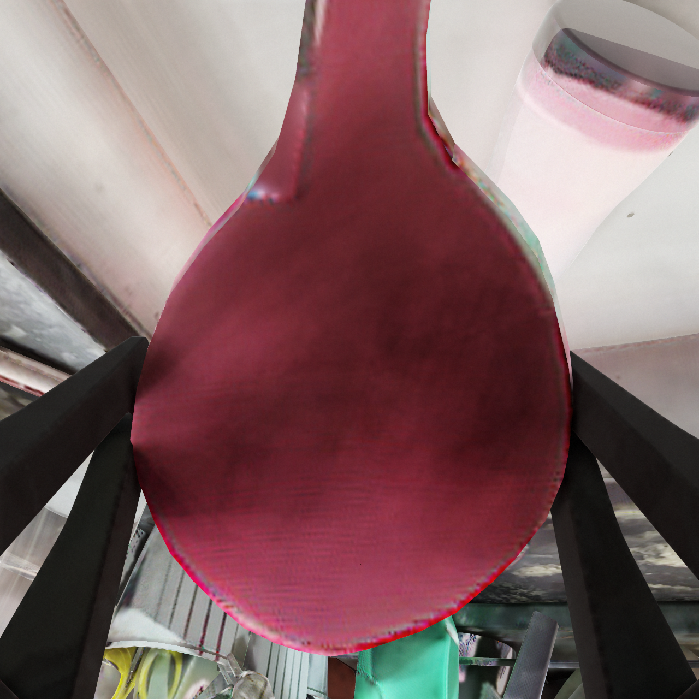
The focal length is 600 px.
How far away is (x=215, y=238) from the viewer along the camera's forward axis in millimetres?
97

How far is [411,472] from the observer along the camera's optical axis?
108mm

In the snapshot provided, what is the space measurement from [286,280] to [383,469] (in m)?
0.038

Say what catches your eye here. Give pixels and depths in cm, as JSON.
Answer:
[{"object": "dark red serving spoon", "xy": [342, 345], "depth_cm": 10.4}]

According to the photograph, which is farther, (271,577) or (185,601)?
(185,601)

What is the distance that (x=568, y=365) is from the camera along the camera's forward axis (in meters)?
0.099

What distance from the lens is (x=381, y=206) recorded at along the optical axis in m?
0.093

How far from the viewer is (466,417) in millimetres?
104

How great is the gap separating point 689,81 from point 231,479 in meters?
0.216

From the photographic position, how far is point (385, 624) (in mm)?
112

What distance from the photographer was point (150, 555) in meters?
0.363

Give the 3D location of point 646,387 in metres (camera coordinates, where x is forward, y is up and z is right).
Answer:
(0.337, -0.021, 0.166)

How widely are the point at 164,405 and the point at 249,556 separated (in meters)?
0.033

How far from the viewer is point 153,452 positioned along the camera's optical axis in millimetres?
109

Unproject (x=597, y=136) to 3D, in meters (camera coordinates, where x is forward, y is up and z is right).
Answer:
(0.226, 0.080, 0.093)

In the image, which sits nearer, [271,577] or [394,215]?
[394,215]

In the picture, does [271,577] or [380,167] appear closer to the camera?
[380,167]
